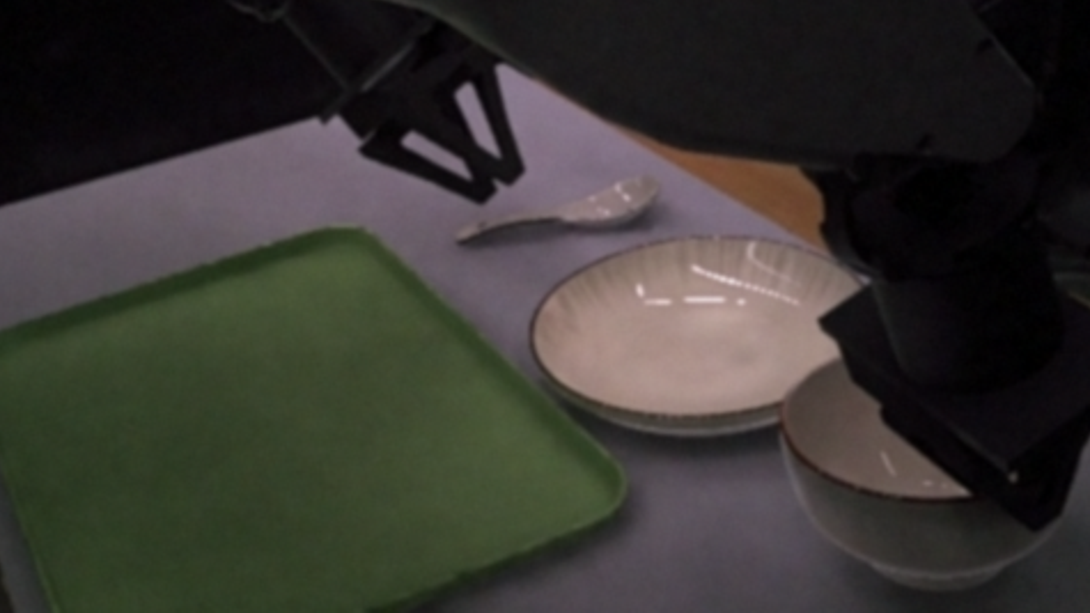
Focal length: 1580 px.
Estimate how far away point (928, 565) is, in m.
0.605
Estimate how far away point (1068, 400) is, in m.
0.511
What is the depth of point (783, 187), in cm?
107.8
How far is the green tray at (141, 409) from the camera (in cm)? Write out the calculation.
Real size ≈ 26.9 cm
Edges: (21, 528), (518, 368)
Apparent size = √((518 − 21)² + (528 − 368)²) = 522 px
Distance = focal length × real size ÷ apparent size = 1580 × 26.9 ÷ 522 = 81.4 cm
